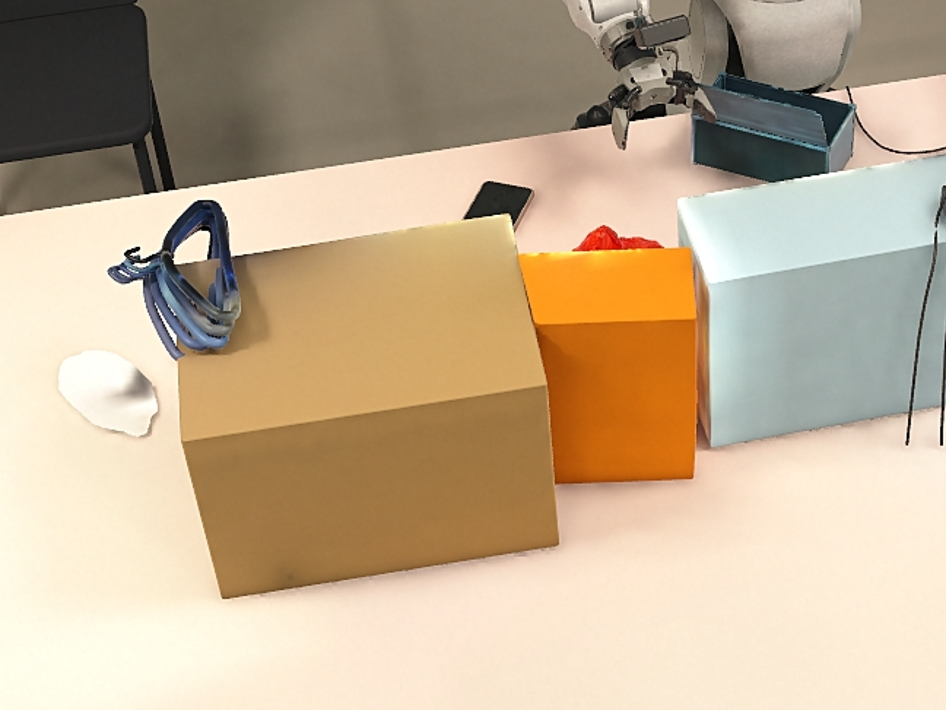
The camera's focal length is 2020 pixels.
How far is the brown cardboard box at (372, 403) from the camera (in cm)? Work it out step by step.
Actual size ≈ 40.2 cm
Opposite edges: (181, 435), (545, 376)
Apparent size = √((545 - 181)² + (435 - 376)²) = 369 px
Depth = focal length · actual size / apparent size = 2020 · 40.2 / 369 = 220.1 cm
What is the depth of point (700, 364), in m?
2.468
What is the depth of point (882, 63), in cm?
431.6
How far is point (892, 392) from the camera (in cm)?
249.5
